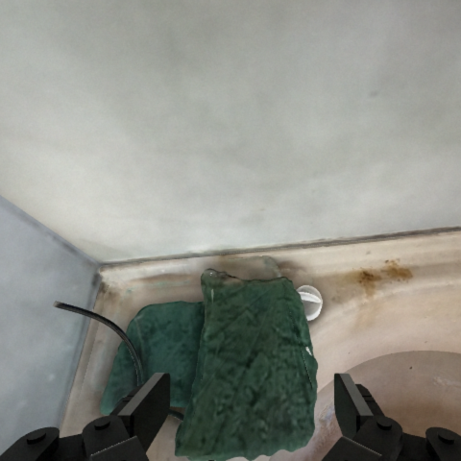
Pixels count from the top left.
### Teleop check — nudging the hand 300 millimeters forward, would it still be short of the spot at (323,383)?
No

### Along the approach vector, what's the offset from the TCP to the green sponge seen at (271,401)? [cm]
1.3 centimeters

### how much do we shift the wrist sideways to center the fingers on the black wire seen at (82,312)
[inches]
4.0 inches left

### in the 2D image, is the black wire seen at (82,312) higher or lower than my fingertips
Higher

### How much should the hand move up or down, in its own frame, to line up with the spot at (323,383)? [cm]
7.4 centimeters down

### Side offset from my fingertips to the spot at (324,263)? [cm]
5.5 centimeters right

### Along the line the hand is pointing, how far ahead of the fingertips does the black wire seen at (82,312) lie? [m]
0.011 meters

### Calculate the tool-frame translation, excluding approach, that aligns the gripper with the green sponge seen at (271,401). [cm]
1.0 centimeters right, 1.6 centimeters down

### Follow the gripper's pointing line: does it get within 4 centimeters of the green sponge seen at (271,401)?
Yes

